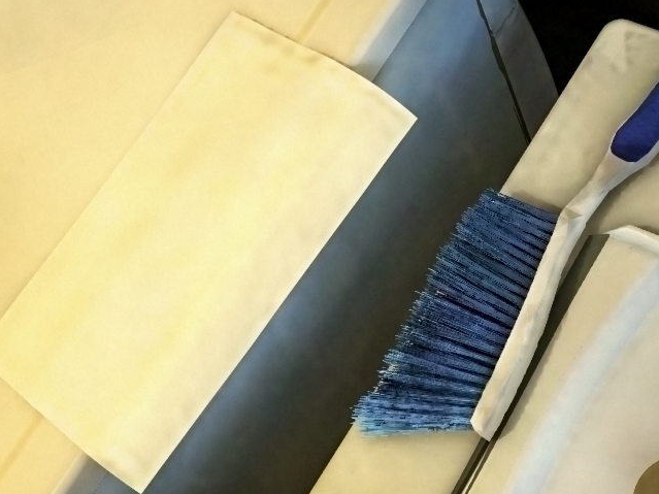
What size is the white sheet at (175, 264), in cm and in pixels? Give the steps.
True size ≈ 28.7 cm
Edge pixels: (55, 426), (329, 58)
Apparent size = √((329 - 55)² + (426 - 58)²) = 459 px
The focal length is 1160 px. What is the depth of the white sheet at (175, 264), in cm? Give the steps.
Distance from the camera = focal length · true size / apparent size = 1160 · 28.7 / 459 = 72.5 cm
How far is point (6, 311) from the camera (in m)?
0.771
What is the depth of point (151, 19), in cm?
81.9
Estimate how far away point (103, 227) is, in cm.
76.5
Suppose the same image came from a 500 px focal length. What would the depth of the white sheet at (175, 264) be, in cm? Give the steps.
Distance from the camera = focal length · true size / apparent size = 500 · 28.7 / 459 = 31.3 cm
